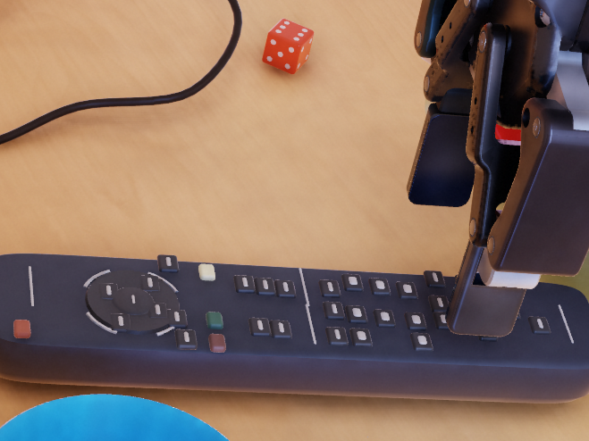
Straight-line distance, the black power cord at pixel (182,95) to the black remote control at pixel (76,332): 16.3 centimetres.
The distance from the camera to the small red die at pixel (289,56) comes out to 86.7 centimetres.
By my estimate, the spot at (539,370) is 71.4 centimetres from the camera.
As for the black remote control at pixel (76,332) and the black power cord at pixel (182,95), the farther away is the black power cord.
